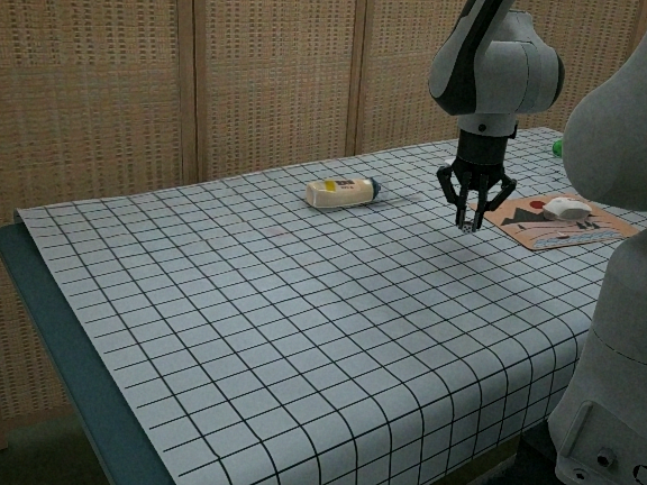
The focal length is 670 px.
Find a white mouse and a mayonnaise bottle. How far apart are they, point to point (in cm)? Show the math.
White mouse: pixel (559, 207), depth ≈ 125.3 cm
Mayonnaise bottle: pixel (360, 191), depth ≈ 124.8 cm
Gap in the image plane ≈ 37.7 cm
Depth gap = 125.3 - 124.8 = 0.5 cm
Total distance = sqrt(gap in the image plane^2 + depth gap^2) = sqrt(37.7^2 + 0.5^2) = 37.7 cm
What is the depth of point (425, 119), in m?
2.092
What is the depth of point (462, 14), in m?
0.845
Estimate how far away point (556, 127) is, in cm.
222.2
